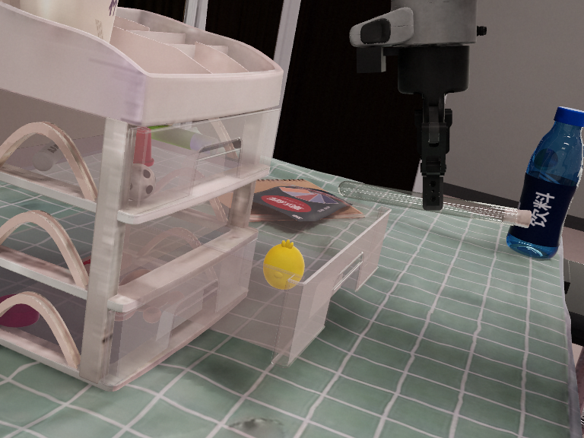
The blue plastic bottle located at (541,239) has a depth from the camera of 93.6 cm.
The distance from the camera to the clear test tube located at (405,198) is 75.0 cm.
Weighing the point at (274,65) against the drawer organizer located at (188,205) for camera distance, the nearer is the drawer organizer located at (188,205).
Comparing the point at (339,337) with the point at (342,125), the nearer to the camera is the point at (339,337).
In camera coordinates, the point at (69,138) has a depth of 44.0 cm.
